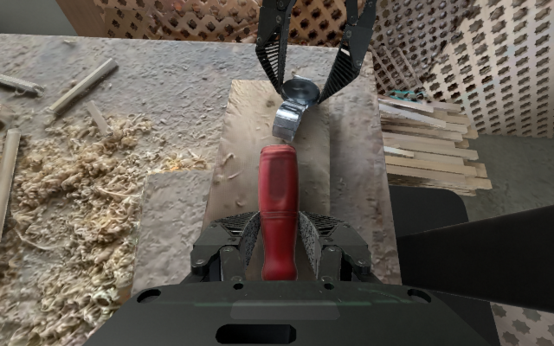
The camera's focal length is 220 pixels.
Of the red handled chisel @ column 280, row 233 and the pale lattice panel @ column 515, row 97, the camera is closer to the red handled chisel.
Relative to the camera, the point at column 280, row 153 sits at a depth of 19.0 centimeters.
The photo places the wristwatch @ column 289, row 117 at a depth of 20.2 centimeters.
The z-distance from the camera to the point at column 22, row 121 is 28.7 centimeters.
